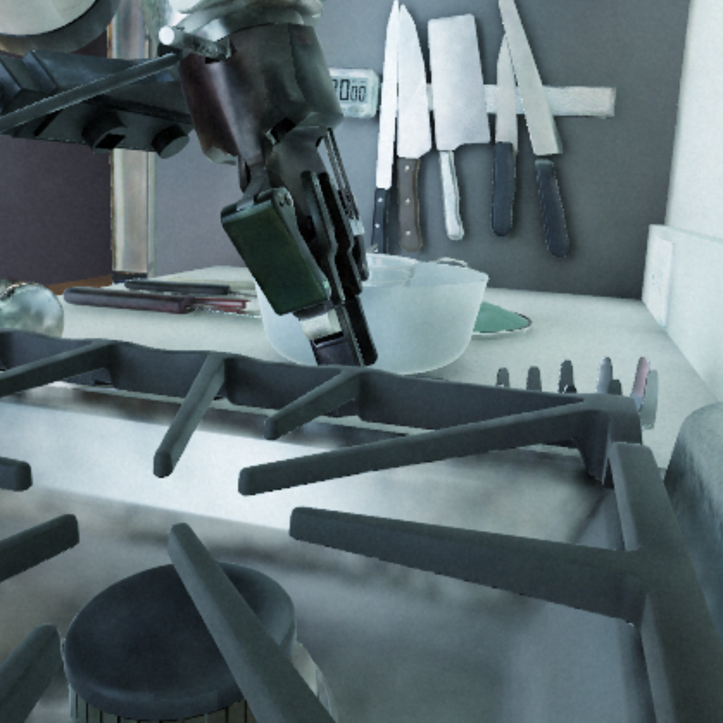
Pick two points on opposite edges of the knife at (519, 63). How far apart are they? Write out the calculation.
Actual size ~ 20.9 cm
Opposite edges: (498, 0), (549, 153)
Apparent size = sqrt((549 - 498)**2 + (153 - 0)**2) = 161 px
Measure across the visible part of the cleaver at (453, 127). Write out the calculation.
Actual size ~ 7.2 cm
Opposite edges: (434, 130), (488, 123)
Apparent size = sqrt((488 - 434)**2 + (130 - 123)**2) = 54 px
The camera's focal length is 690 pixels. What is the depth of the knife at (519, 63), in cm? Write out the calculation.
Depth = focal length * actual size / apparent size = 690 * 20.9 / 161 = 89.6 cm
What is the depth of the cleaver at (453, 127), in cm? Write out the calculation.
Depth = focal length * actual size / apparent size = 690 * 7.2 / 54 = 92.0 cm
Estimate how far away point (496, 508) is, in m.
0.289
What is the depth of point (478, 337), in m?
0.606
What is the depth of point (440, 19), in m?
0.916
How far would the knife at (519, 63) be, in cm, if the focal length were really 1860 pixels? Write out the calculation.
Depth = focal length * actual size / apparent size = 1860 * 20.9 / 161 = 241.5 cm
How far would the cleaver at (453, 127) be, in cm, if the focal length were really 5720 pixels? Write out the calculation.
Depth = focal length * actual size / apparent size = 5720 * 7.2 / 54 = 762.7 cm
